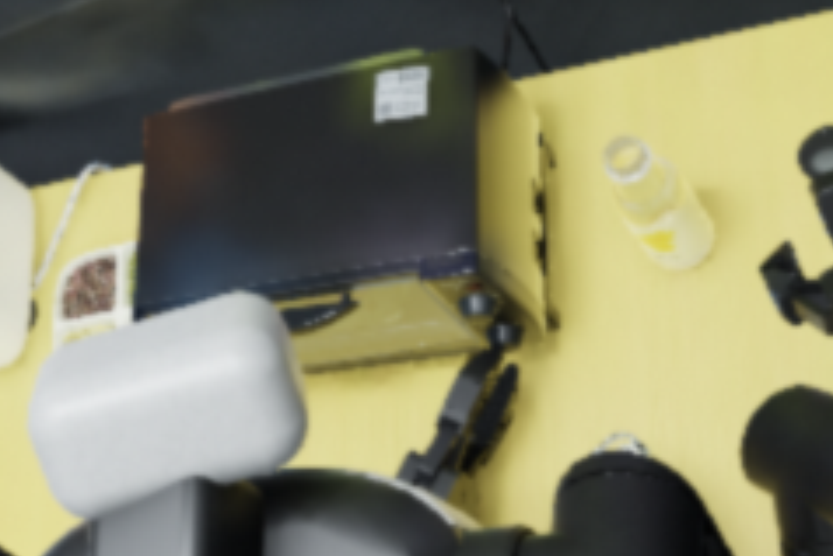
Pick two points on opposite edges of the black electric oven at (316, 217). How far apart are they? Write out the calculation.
Real size ~ 39.5 cm
Opposite edges: (136, 238), (548, 190)
Size in pixels = sqrt((548 - 136)**2 + (238 - 190)**2) = 415 px
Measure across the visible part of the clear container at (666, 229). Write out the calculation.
Real size ~ 6.2 cm
Opposite edges: (626, 221), (685, 179)
Size in pixels = sqrt((685 - 626)**2 + (221 - 179)**2) = 72 px
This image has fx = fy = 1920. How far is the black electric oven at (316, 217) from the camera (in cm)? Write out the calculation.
Distance from the camera = focal length * real size / size in pixels = 1920 * 39.5 / 415 = 182.7 cm
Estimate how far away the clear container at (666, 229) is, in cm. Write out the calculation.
Distance from the camera = focal length * real size / size in pixels = 1920 * 6.2 / 72 = 165.3 cm
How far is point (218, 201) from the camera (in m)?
1.83
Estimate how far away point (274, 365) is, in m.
1.06
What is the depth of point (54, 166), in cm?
243.7
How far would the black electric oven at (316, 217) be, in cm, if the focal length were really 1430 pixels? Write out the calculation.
Distance from the camera = focal length * real size / size in pixels = 1430 * 39.5 / 415 = 136.1 cm
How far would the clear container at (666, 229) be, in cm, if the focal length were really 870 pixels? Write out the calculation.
Distance from the camera = focal length * real size / size in pixels = 870 * 6.2 / 72 = 74.9 cm
